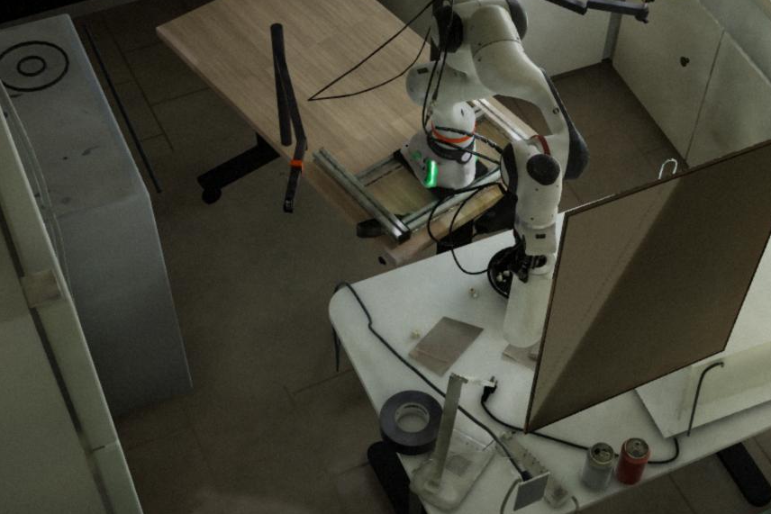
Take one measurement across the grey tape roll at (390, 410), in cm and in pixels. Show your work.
Physical size ≈ 15.8 cm
Edges: (402, 454), (415, 390)
Apparent size = √((415 - 402)² + (454 - 390)²) = 65 px
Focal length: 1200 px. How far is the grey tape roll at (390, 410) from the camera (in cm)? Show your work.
Distance = focal length × physical size / apparent size = 1200 × 15.8 / 65 = 291.7 cm
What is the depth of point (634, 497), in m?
3.613
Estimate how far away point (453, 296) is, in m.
3.084
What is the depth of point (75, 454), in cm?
241.3
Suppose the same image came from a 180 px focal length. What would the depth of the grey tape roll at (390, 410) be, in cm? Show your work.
Distance = focal length × physical size / apparent size = 180 × 15.8 / 65 = 43.8 cm
